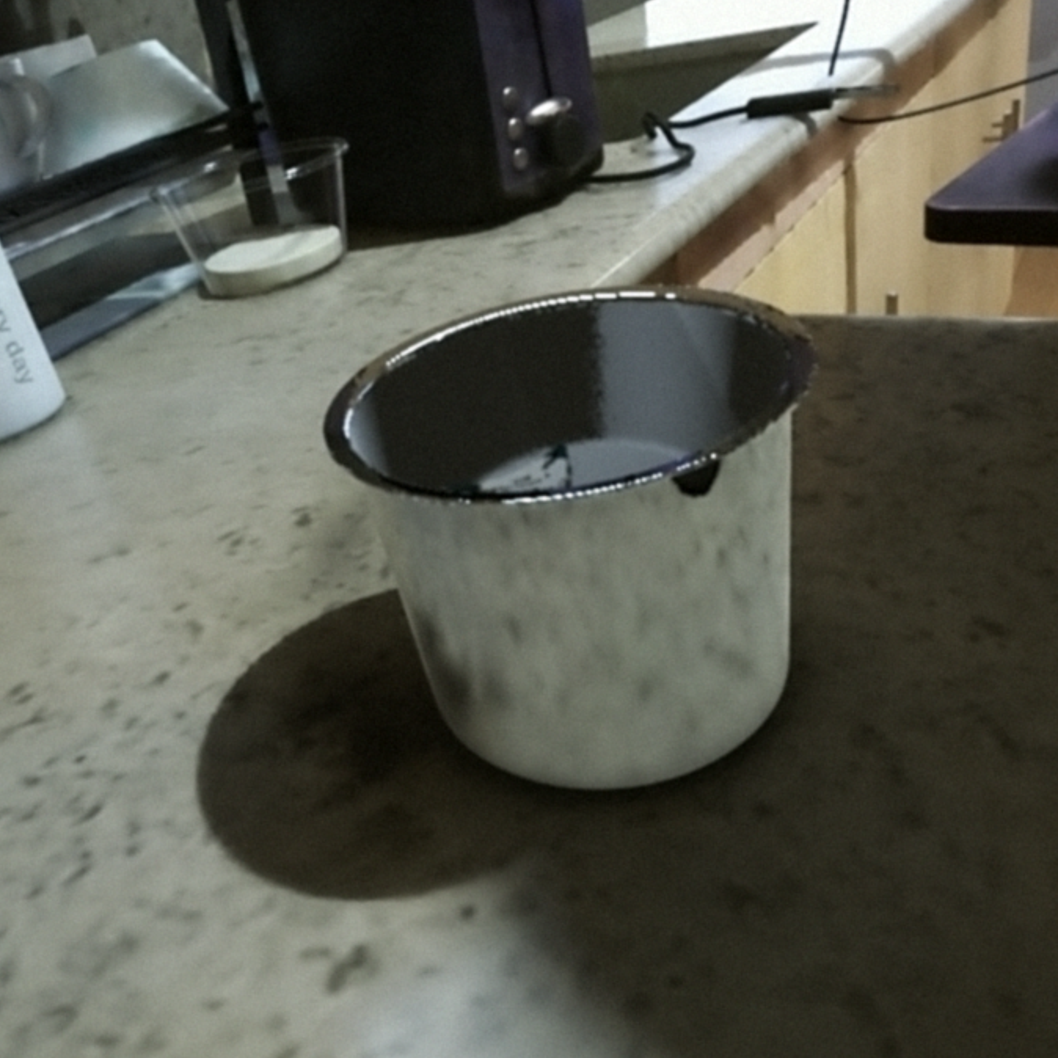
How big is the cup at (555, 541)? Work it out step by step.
True span ≈ 12.0 cm
Edge pixels: (533, 779), (580, 289)
Span in the image = √((580 − 533)² + (779 − 289)²) = 492 px
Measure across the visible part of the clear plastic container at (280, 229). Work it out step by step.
True span ≈ 10.7 cm
Edge pixels: (182, 242), (343, 198)
Span in the image = √((343 − 182)² + (242 − 198)²) = 167 px
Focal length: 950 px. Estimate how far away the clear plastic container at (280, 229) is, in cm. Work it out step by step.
Distance = focal length × true span / span in the image = 950 × 10.7 / 167 = 60.9 cm
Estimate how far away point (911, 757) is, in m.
0.193
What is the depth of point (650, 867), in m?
0.184
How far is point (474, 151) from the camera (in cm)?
59.7
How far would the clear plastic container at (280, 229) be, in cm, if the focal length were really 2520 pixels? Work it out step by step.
Distance = focal length × true span / span in the image = 2520 × 10.7 / 167 = 161.5 cm
